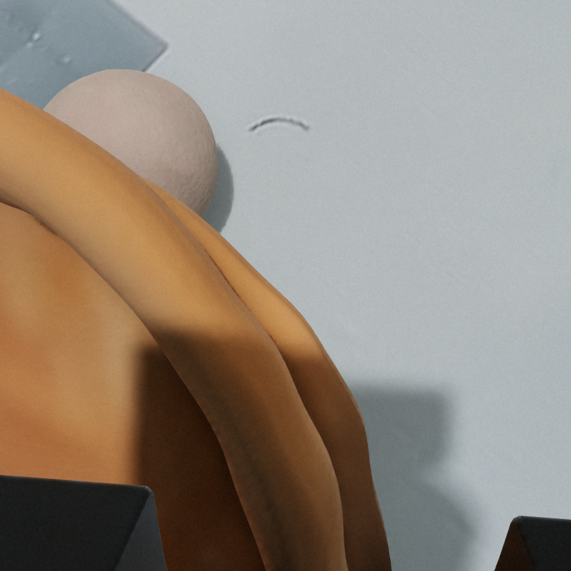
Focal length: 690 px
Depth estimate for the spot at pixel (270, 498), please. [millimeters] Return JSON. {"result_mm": 112}
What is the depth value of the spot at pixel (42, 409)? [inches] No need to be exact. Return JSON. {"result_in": 6}
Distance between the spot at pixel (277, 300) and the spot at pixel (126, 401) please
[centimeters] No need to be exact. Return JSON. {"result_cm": 4}
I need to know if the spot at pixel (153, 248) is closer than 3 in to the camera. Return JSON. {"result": false}
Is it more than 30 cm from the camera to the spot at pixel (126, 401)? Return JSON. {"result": false}
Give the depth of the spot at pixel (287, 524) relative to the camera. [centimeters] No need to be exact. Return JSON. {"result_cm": 11}
